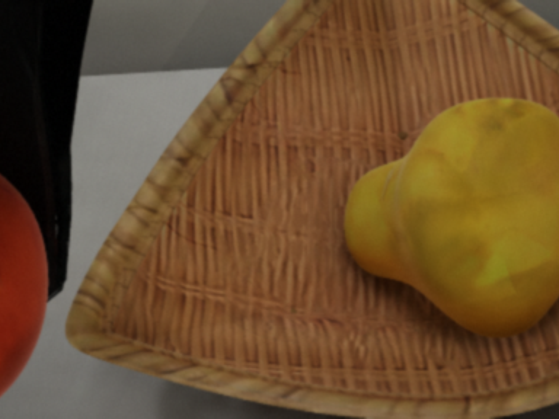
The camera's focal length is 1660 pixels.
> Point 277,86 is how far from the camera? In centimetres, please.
It's roughly 60.3 cm from the lens.
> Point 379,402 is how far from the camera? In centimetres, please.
It's roughly 48.5 cm from the lens.
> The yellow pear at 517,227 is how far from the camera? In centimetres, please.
It's roughly 49.9 cm from the lens.
